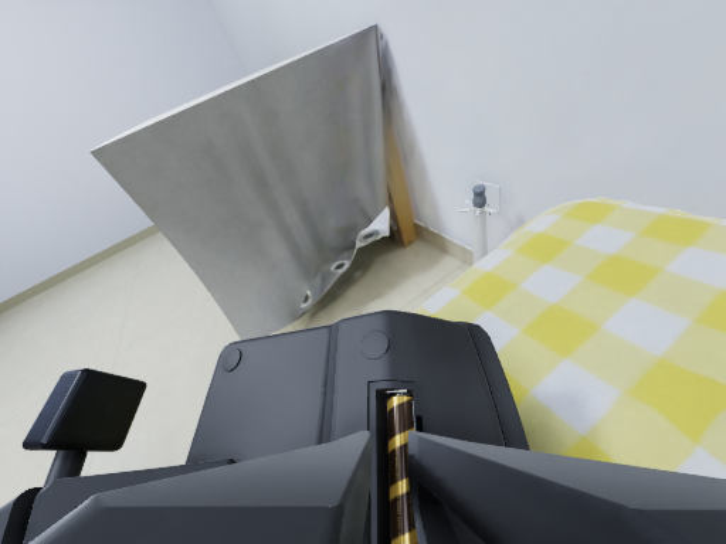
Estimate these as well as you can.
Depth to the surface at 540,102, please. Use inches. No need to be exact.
22 inches
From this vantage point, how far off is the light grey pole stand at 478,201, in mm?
708 millimeters
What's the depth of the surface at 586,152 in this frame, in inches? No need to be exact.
21 inches
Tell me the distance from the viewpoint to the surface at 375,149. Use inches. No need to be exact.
38 inches
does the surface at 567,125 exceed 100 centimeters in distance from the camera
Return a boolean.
False
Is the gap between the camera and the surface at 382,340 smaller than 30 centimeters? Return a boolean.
True
